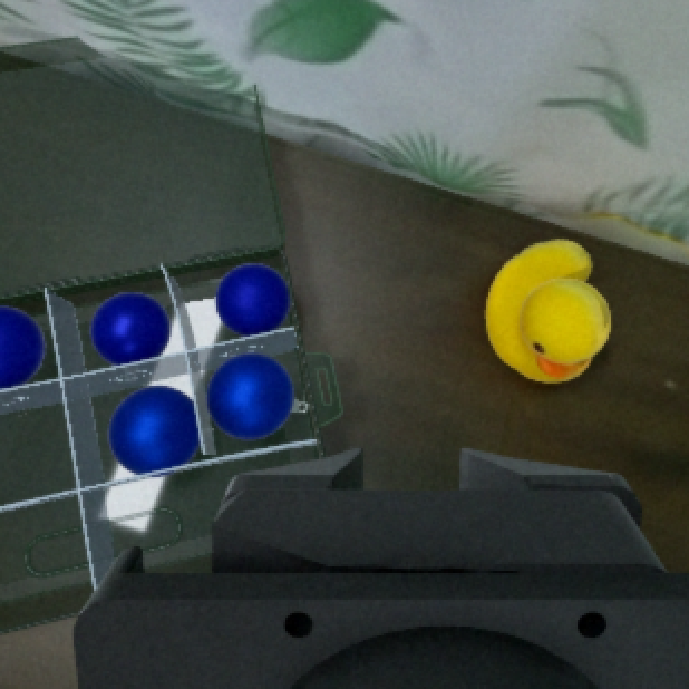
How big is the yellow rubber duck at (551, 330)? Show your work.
Real span ≈ 9.2 cm
Endpoints: (523, 252), (569, 378)
Span in the image = √((569 − 523)² + (378 − 252)²) = 134 px
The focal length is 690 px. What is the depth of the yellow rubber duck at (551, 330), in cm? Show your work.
Depth = focal length × real span ÷ span in the image = 690 × 9.2 ÷ 134 = 47.4 cm
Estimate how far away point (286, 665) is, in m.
0.10
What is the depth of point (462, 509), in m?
0.12
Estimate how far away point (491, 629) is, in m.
0.09
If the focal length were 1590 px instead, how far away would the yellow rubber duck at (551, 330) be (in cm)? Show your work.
Depth = focal length × real span ÷ span in the image = 1590 × 9.2 ÷ 134 = 109.2 cm
